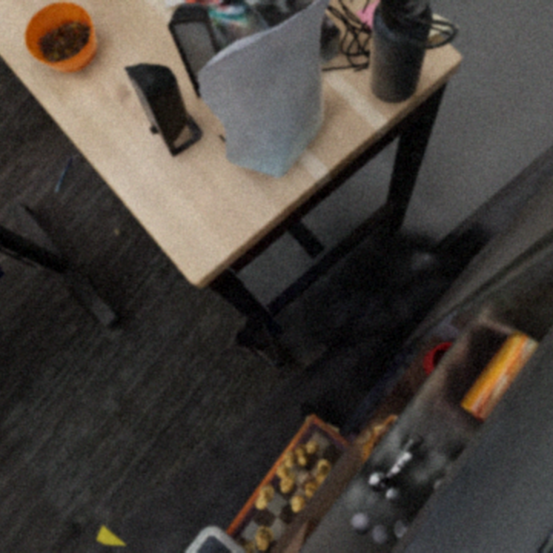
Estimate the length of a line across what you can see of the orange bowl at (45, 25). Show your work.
Real span ≈ 12.8 cm
Opposite edges: (24, 36), (95, 36)
Apparent span = 95 - 24 = 71 px
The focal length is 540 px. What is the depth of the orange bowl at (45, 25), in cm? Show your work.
Distance = focal length × real span / apparent span = 540 × 12.8 / 71 = 97.4 cm
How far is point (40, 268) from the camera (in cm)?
191.9
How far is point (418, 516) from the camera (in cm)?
29.8
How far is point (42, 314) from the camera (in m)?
1.88
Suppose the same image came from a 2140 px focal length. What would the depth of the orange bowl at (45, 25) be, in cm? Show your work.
Distance = focal length × real span / apparent span = 2140 × 12.8 / 71 = 385.8 cm
